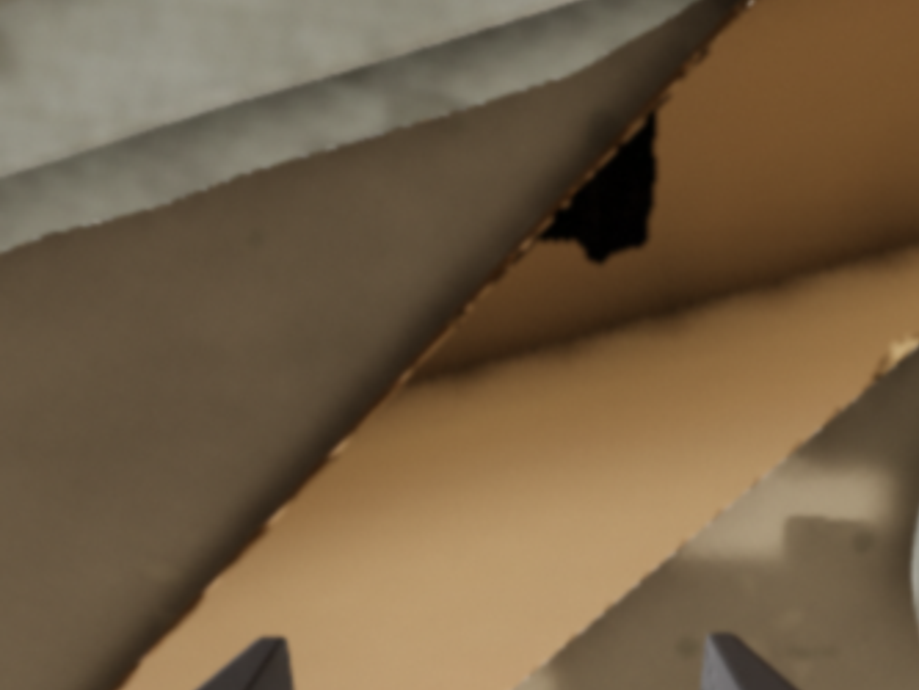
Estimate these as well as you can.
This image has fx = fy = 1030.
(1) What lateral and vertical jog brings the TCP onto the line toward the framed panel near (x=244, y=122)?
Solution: 3.9 centimetres left, 4.7 centimetres up.
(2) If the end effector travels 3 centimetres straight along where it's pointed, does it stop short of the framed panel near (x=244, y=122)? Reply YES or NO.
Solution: YES.
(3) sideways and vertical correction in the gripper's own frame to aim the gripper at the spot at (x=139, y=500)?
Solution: 6.8 centimetres left, 2.5 centimetres down.
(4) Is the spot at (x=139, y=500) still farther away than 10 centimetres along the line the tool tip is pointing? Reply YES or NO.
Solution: NO.
